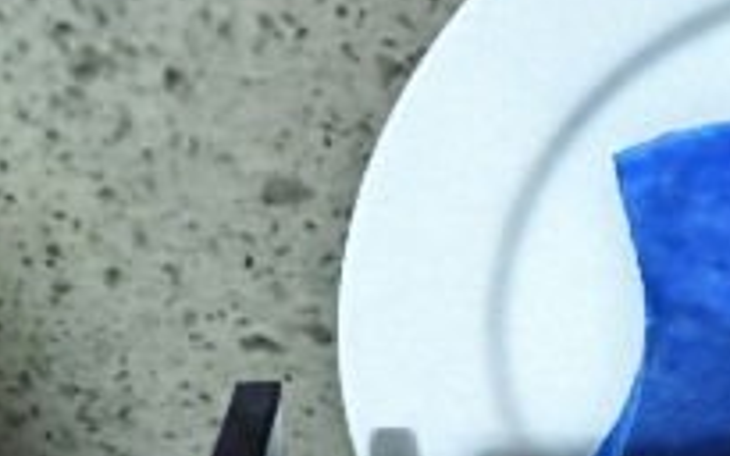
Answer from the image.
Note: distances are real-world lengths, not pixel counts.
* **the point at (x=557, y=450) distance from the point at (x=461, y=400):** 0.03 m
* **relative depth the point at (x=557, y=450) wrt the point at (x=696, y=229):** 0.04 m
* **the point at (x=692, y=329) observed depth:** 0.22 m
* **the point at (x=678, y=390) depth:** 0.23 m
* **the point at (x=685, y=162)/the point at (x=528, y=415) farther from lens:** The point at (x=528, y=415)
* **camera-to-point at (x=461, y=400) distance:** 0.24 m
